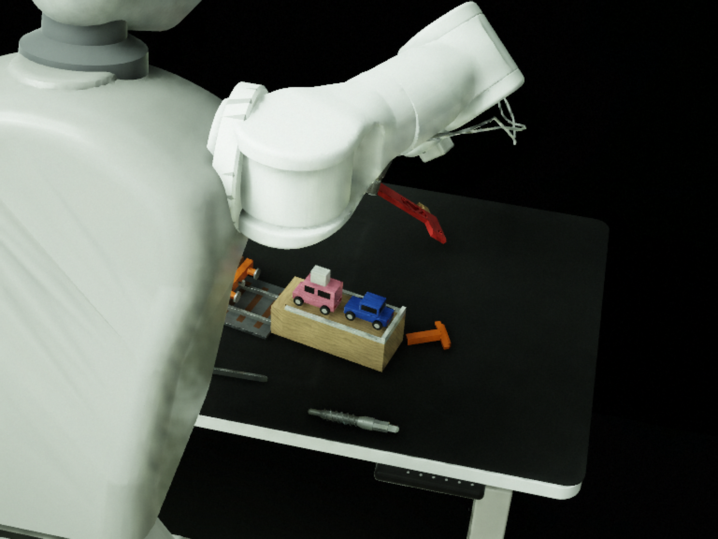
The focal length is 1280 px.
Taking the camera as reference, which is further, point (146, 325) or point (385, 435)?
point (385, 435)

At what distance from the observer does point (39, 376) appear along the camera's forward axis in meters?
1.197

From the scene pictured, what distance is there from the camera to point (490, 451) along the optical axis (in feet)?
5.624

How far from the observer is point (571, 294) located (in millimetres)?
1977

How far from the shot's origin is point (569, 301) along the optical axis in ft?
6.441

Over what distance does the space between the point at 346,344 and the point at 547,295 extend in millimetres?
350

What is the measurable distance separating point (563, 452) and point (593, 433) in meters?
0.980

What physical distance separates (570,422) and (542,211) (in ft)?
1.589

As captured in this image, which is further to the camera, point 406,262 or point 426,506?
point 426,506

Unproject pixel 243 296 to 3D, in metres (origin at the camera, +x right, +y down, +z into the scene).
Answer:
(-0.173, 0.040, 1.923)

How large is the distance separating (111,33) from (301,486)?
4.882ft

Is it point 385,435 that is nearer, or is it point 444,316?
point 385,435

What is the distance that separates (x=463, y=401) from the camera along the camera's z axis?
1784 mm

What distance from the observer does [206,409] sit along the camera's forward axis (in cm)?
174.6

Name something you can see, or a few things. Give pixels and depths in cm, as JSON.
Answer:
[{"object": "threaded shaft", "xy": [329, 414], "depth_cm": 173.2}, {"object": "orange t-shaped block", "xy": [428, 336], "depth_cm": 186.3}, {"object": "pink van", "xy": [322, 289], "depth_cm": 180.7}, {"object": "blue car", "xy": [373, 312], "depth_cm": 179.8}, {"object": "buffer beam", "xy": [248, 269], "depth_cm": 191.0}]

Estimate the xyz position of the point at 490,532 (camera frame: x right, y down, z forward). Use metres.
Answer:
(0.217, 0.436, 2.123)

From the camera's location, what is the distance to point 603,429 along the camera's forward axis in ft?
8.804

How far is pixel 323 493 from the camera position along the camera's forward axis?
2511 millimetres
